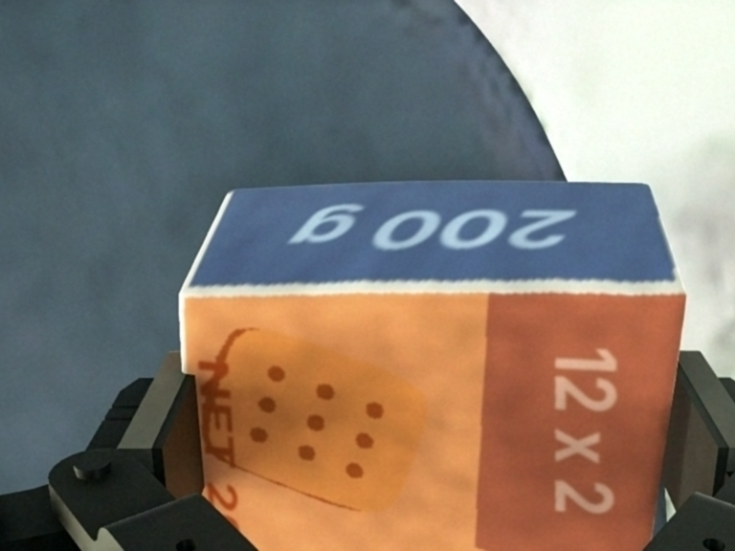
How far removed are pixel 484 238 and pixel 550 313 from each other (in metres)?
0.02

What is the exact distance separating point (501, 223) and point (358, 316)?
0.03 metres

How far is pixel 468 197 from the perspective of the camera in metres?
0.18

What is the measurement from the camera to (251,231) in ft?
0.58

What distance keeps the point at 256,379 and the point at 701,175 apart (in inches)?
4.93

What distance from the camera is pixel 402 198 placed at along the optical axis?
18.4cm

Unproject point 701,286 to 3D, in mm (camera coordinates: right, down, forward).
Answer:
(84, 3, 236)

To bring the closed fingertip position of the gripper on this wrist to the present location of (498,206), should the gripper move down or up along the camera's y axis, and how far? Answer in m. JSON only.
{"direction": "up", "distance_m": 0.034}

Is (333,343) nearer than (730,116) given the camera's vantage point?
Yes

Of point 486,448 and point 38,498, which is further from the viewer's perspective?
point 486,448

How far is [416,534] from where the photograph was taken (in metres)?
0.17

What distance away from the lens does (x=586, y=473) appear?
15.9 centimetres

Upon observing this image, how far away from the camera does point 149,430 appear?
146 mm

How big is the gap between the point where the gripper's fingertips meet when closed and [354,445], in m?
0.03

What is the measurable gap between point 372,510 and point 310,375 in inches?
1.09

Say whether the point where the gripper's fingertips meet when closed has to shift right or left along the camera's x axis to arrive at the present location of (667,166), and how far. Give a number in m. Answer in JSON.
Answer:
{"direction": "right", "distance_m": 0.060}

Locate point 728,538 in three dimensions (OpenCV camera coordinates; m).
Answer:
(0.041, 0.030, 0.108)

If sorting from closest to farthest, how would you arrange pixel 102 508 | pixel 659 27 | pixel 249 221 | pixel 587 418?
pixel 102 508 → pixel 587 418 → pixel 249 221 → pixel 659 27

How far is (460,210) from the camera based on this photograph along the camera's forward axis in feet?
0.58

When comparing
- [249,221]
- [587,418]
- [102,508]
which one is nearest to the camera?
[102,508]

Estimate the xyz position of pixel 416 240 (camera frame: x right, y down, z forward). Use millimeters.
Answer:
(9, -6, 167)

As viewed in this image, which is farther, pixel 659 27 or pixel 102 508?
pixel 659 27

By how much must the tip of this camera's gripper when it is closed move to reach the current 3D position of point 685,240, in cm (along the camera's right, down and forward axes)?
(6.6, -3.0, 5.1)

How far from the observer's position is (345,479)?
166 mm

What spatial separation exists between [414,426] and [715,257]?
0.11 meters

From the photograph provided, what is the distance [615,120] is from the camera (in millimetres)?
226

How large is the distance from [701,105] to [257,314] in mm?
124
